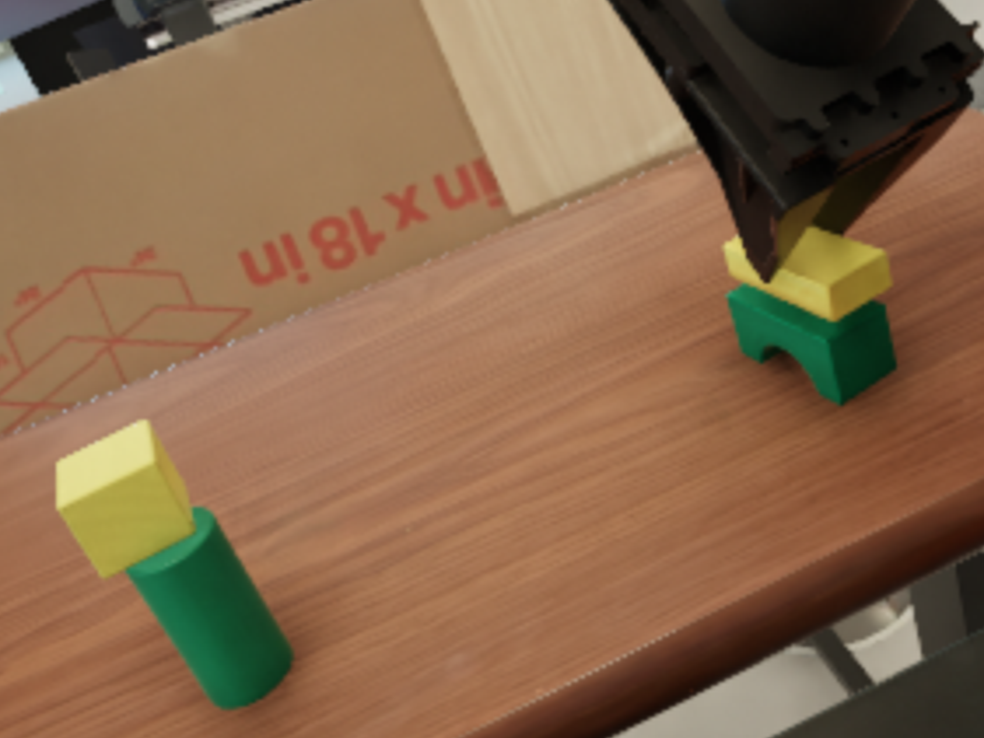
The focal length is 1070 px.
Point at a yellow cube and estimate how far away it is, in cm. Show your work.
Position in the image: (117, 473)
Edge pixels: (93, 444), (152, 555)
Span in the image = sqrt((152 - 93)^2 + (555 - 444)^2) = 126 px
True span: about 3.9 cm
Depth = focal length * true span / span in the image = 1070 * 3.9 / 126 = 33.1 cm
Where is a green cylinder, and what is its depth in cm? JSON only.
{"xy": [236, 669], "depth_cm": 33.7}
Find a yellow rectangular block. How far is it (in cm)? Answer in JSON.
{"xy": [845, 285], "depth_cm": 37.0}
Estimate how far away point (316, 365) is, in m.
0.538
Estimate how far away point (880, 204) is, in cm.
51.8
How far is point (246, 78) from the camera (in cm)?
64.0
